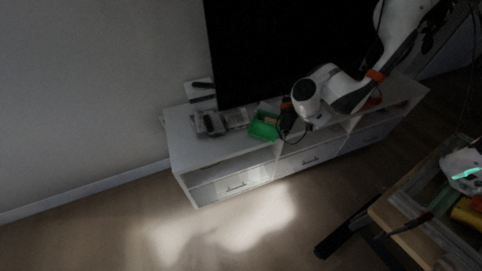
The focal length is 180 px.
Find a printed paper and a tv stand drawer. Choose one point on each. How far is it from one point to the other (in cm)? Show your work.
Printed paper: pixel (234, 117), depth ≈ 96.9 cm
Tv stand drawer: pixel (212, 193), depth ≈ 110.1 cm
Difference in the image plane ≈ 47.7 cm
Depth difference = 110.1 − 96.9 = 13.2 cm
Total distance = √(difference in the image plane² + depth difference²) = √(47.7² + 13.2²) = 49.5 cm
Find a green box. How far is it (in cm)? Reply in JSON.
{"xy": [263, 128], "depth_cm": 89.3}
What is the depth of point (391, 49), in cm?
45.3
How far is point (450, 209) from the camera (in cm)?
56.8
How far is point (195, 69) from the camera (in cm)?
98.5
